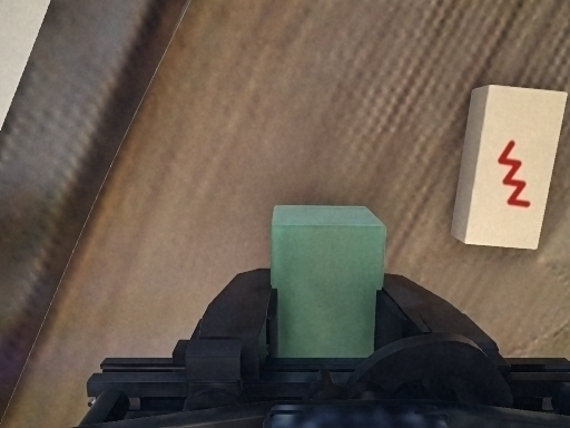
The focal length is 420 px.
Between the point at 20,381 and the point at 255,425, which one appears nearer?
the point at 255,425

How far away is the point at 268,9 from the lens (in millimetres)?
161

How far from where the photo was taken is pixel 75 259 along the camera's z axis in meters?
0.179

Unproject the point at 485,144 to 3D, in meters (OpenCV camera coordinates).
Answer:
(0.075, -0.026, 0.156)

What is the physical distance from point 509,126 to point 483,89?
0.017 meters

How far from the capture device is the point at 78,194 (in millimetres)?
177

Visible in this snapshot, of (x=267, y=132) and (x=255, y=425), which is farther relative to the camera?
(x=267, y=132)

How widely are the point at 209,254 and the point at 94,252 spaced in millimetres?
49

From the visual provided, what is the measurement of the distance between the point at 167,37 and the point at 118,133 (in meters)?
0.043

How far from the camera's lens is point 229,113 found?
16.8 centimetres

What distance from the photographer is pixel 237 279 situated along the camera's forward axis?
0.117 meters

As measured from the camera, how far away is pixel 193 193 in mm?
174

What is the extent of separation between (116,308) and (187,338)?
0.111 ft

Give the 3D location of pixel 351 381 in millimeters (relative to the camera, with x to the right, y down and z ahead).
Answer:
(12, 30, 74)

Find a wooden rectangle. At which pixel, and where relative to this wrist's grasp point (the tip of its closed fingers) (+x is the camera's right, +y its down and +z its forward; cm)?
(485, 207), offset (6.6, -3.0, 3.0)

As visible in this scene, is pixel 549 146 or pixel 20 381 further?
pixel 20 381

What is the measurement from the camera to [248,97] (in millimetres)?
167

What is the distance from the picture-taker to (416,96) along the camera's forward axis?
6.59 inches
